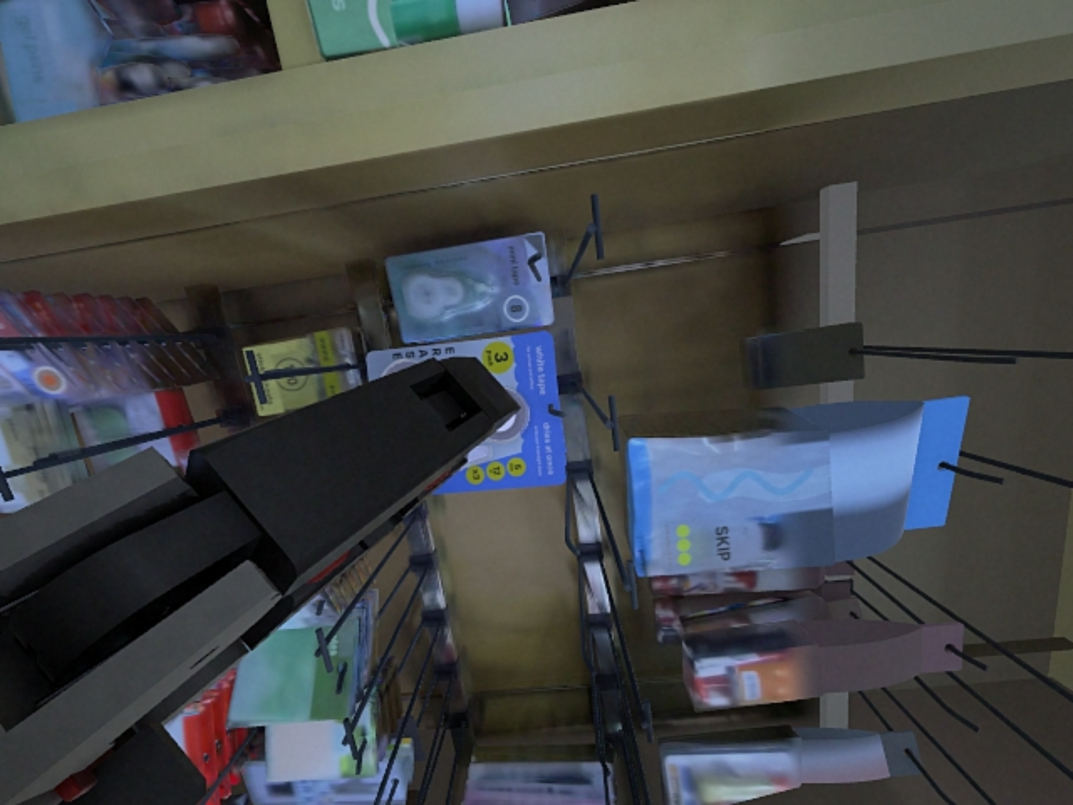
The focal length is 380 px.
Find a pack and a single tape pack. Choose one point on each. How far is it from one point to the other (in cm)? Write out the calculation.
Pack: at (793, 651), depth ≈ 32.9 cm
Single tape pack: at (458, 279), depth ≈ 35.8 cm
Difference in the image plane ≈ 44.1 cm
Depth difference = 35.8 - 32.9 = 2.9 cm
Straight-line distance = sqrt(difference in the image plane^2 + depth difference^2) = sqrt(44.1^2 + 2.9^2) = 44.2 cm
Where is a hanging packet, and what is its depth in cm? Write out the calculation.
Position in the image: (715, 490)
Opposite edges: (622, 496), (953, 476)
Size in pixels = sqrt((953 - 622)^2 + (496 - 476)^2) = 332 px
True size ≈ 28.5 cm
Depth = focal length * true size / size in pixels = 380 * 28.5 / 332 = 32.6 cm
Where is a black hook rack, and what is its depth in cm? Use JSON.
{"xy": [604, 711], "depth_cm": 55.7}
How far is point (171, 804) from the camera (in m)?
0.10
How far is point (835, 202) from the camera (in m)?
0.41
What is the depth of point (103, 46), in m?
0.26
